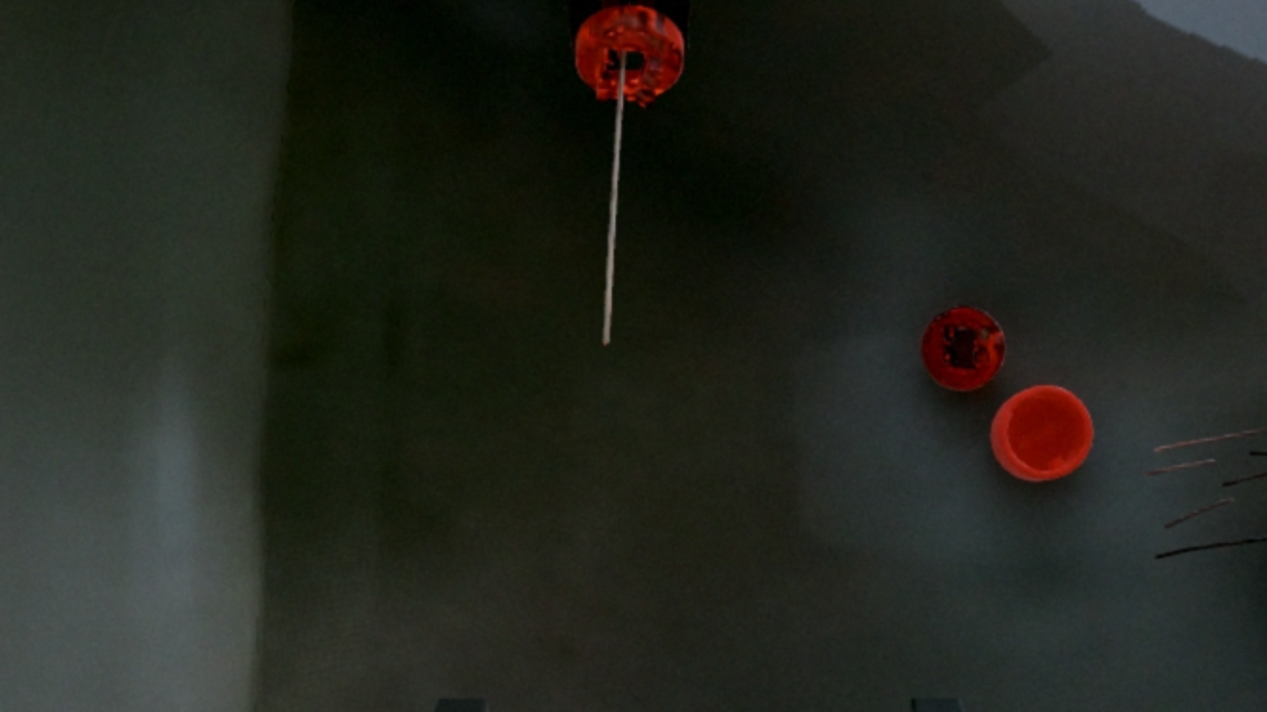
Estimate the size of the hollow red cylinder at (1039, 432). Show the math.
True size ≈ 1.5 cm
Endpoints: (991, 432), (1092, 432)
Apparent size = 1092 - 991 = 101 px
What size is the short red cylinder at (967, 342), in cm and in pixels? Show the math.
True size ≈ 1.3 cm
Endpoints: (932, 378), (993, 318)
Apparent size = √((993 - 932)² + (378 - 318)²) = 86 px
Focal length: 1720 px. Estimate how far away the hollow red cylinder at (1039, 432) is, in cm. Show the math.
Distance from the camera = focal length × true size / apparent size = 1720 × 1.5 / 101 = 25.5 cm
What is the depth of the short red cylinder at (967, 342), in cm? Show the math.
Distance from the camera = focal length × true size / apparent size = 1720 × 1.3 / 86 = 26.0 cm
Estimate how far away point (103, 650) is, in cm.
27.4
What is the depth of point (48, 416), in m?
0.28
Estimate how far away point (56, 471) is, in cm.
27.5
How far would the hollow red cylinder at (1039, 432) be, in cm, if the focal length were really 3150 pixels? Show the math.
Distance from the camera = focal length × true size / apparent size = 3150 × 1.5 / 101 = 46.8 cm
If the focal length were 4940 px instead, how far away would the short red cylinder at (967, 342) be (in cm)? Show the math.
Distance from the camera = focal length × true size / apparent size = 4940 × 1.3 / 86 = 74.7 cm
